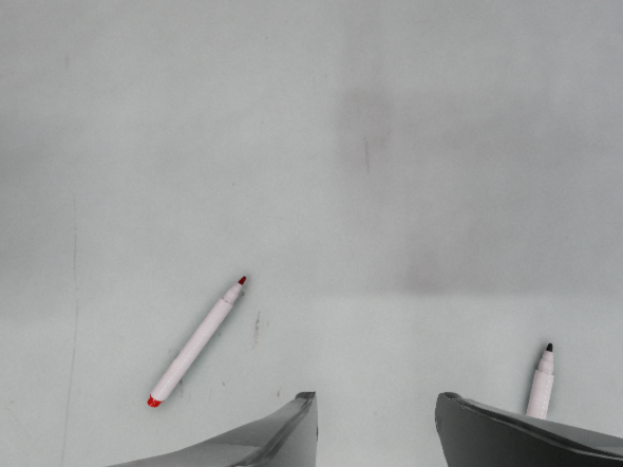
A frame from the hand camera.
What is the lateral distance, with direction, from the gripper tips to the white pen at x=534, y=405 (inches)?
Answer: Right: 4 inches.
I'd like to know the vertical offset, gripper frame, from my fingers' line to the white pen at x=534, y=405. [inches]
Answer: Down: 3 inches.
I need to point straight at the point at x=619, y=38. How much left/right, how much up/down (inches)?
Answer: Right: 8 inches and up: 6 inches.
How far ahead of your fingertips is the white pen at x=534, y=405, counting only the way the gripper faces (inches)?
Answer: Around 2 inches.
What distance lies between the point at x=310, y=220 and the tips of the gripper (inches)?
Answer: Around 5 inches.
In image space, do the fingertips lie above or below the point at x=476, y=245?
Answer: Below.
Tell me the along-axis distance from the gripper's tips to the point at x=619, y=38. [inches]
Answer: Around 8 inches.
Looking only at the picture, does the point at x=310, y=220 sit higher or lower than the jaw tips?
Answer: Higher.
